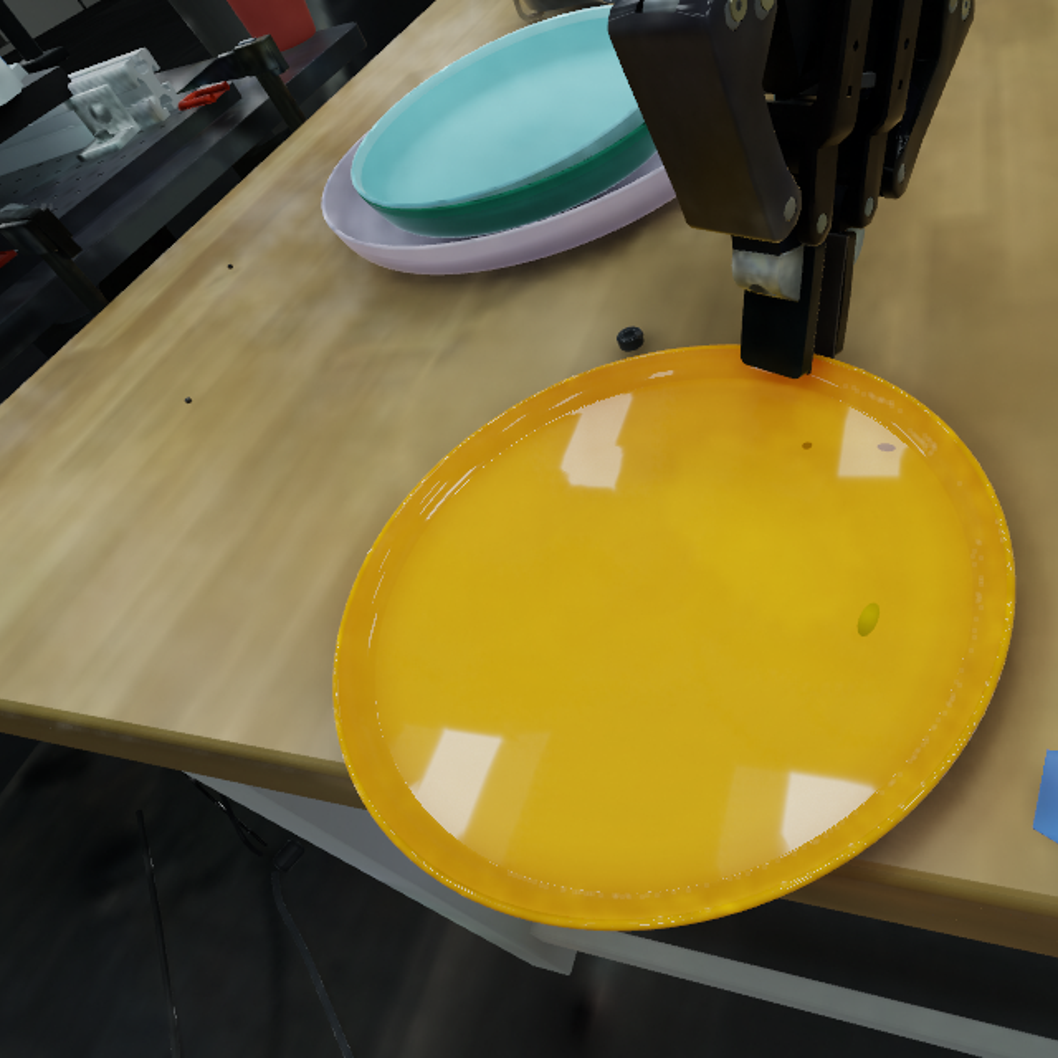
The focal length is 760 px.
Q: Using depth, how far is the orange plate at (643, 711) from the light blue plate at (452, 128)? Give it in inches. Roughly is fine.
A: ~16 inches
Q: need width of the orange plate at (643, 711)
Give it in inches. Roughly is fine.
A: Best guess: 7 inches.
